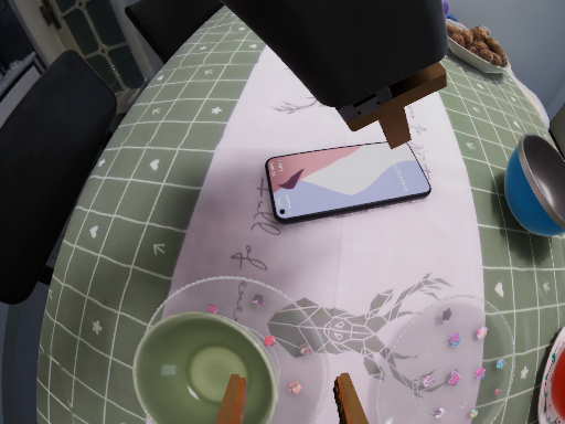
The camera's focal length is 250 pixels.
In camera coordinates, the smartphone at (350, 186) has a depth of 22 centimeters.
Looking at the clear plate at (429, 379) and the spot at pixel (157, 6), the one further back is the spot at pixel (157, 6).
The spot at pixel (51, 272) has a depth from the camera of 27 centimeters.
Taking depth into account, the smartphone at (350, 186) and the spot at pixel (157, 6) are 60 centimeters apart.
